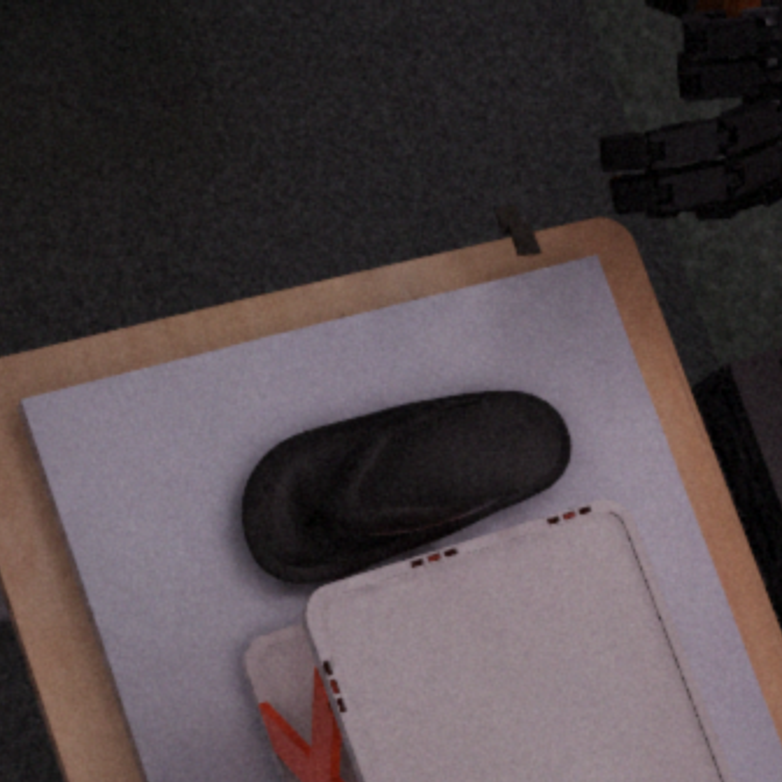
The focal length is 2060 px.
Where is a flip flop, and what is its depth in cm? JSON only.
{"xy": [515, 455], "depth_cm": 161.5}
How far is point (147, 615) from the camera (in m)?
1.506
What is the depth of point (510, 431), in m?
1.619
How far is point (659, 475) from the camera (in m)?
1.688
